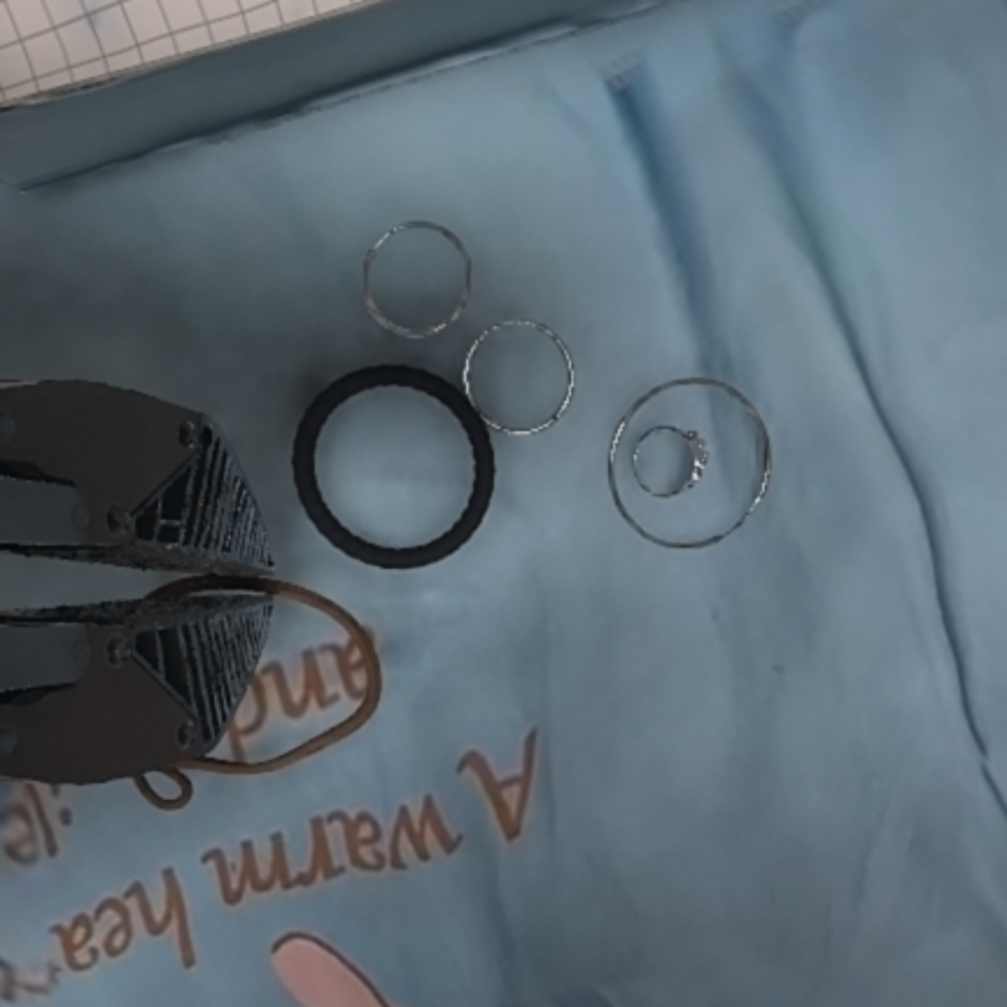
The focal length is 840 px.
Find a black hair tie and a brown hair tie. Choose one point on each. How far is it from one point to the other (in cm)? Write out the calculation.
Black hair tie: pixel (306, 462), depth ≈ 22.6 cm
Brown hair tie: pixel (185, 588), depth ≈ 19.4 cm
Offset across the image ≈ 4.0 cm
Depth offset = 22.6 − 19.4 = 3.2 cm
Distance = √(offset across the image² + depth offset²) = √(4.0² + 3.2²) = 5.1 cm
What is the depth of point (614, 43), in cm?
22.2
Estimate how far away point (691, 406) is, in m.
0.232
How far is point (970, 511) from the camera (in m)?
0.213
